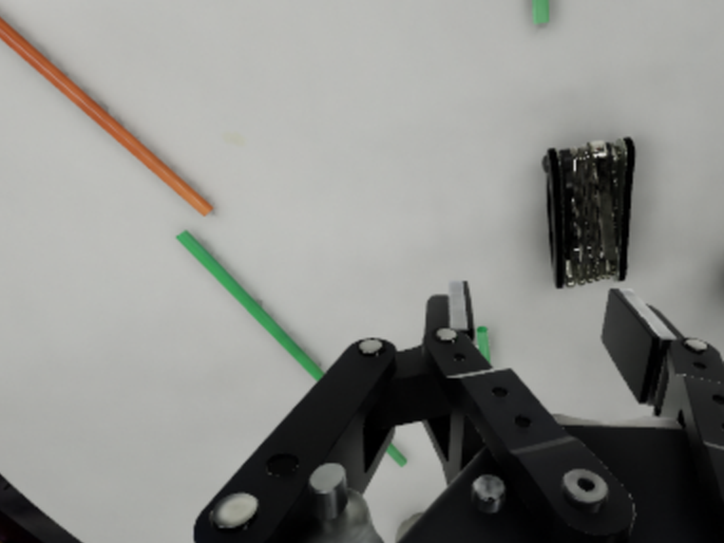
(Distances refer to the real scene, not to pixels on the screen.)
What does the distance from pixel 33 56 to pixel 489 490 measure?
12.25 inches

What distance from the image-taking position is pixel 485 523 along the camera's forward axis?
0.068 metres

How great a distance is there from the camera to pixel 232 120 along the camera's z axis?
0.279m

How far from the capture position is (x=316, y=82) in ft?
0.847

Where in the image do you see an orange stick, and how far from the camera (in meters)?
(92,107), 0.286 meters

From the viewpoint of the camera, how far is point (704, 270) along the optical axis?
0.852 feet

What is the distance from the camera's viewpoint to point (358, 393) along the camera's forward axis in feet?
0.323

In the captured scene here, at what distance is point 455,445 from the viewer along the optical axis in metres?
0.097

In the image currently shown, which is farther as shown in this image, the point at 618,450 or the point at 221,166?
the point at 221,166

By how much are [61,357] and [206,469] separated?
147 mm

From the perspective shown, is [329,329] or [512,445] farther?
[329,329]

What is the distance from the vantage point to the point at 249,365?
14.72 inches

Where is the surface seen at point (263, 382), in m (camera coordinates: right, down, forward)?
(-0.070, 0.085, 0.381)

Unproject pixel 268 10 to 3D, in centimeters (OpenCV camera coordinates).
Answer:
(-4.2, -13.0, 24.6)

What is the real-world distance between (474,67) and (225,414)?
325 mm

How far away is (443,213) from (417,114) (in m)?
0.060

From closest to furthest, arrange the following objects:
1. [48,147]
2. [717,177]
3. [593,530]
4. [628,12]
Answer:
[593,530] → [628,12] → [717,177] → [48,147]

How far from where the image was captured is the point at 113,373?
0.403 m
